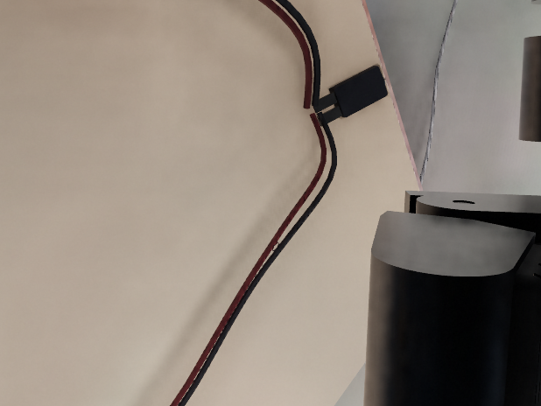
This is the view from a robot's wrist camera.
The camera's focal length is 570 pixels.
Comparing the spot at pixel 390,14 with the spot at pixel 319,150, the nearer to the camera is the spot at pixel 319,150.
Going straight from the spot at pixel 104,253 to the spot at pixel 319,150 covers 6.0cm.
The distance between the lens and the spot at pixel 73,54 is 12.3cm.
